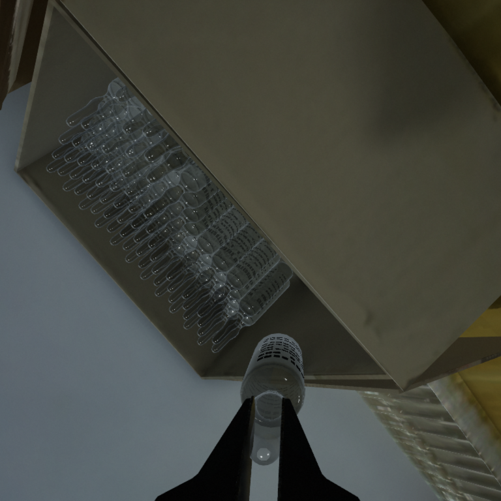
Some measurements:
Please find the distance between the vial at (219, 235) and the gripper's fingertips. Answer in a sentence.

Measured from the fingertips, the vial at (219, 235) is 302 mm away.

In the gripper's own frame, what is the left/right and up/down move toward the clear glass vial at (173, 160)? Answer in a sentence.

For the TCP to aim directly at the clear glass vial at (173, 160), the required in-plane correction is 66 mm to the left and 6 mm up.

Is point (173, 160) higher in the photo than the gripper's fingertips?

Yes.

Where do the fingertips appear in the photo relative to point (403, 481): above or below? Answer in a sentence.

In the photo, the fingertips are above point (403, 481).

